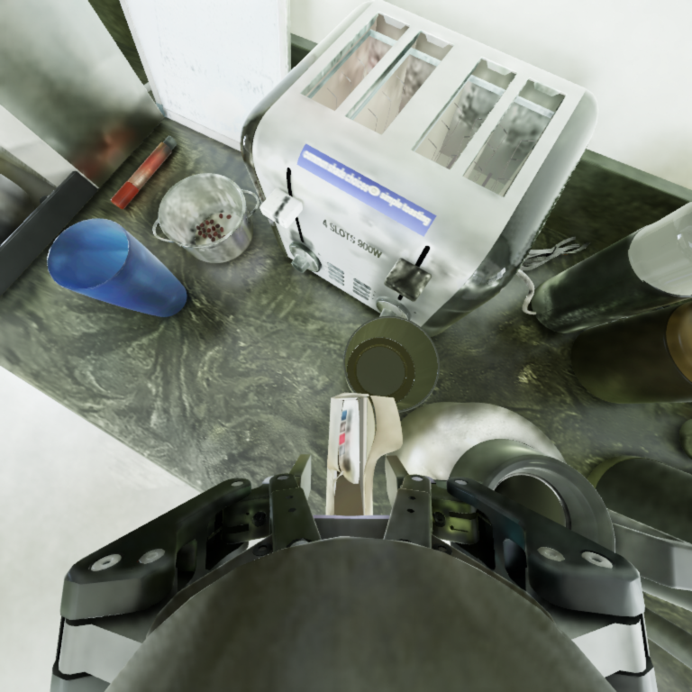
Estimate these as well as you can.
point-to-point distance the blue cup seen at (83, 264)–the round container seen at (210, 193): 19.7 centimeters
direct distance the silver toaster seen at (344, 147)–the food package seen at (350, 420): 22.0 centimeters
the food package seen at (350, 420) range from camera: 16.7 centimeters
the round container seen at (210, 193) z distance from camera: 38.3 centimeters
depth at the blue cup seen at (83, 264): 28.9 centimeters
sensor-to-dark cylindrical container seen at (565, 297) distance: 31.8 centimeters
farther from viewpoint the surface at (625, 192) vs the silver toaster seen at (344, 147): the surface at (625, 192)
nearest to cam (the surface at (494, 364)|the surface at (620, 255)): the surface at (620, 255)
